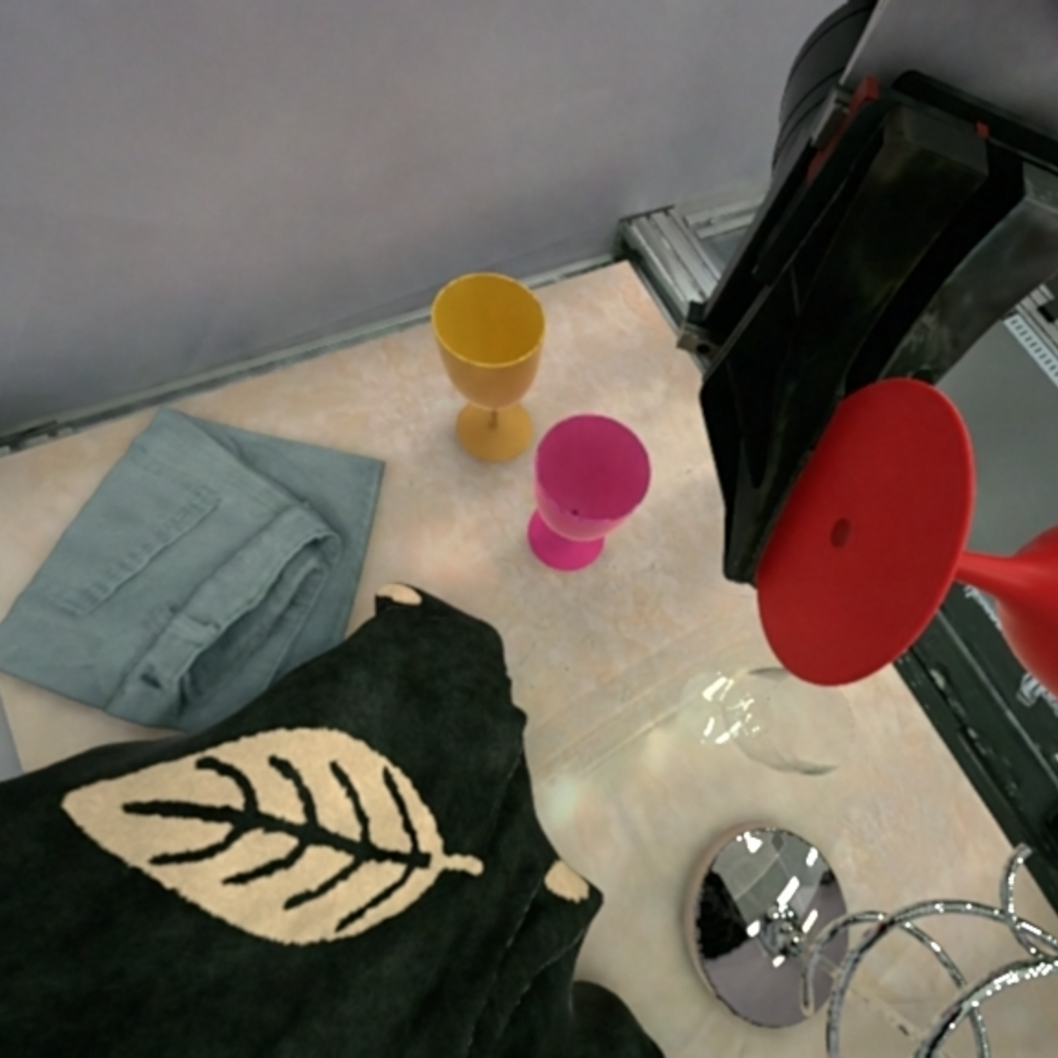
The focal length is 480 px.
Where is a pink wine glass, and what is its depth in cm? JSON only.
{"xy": [577, 495], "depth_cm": 42.7}
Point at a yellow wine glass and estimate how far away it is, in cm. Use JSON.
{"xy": [507, 335], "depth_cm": 41.9}
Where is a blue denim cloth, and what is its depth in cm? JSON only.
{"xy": [151, 557], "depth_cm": 39.9}
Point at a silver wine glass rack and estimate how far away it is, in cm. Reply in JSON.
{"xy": [748, 932], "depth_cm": 38.8}
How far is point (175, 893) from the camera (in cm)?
21.9
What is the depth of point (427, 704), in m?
0.301
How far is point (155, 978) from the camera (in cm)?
20.9
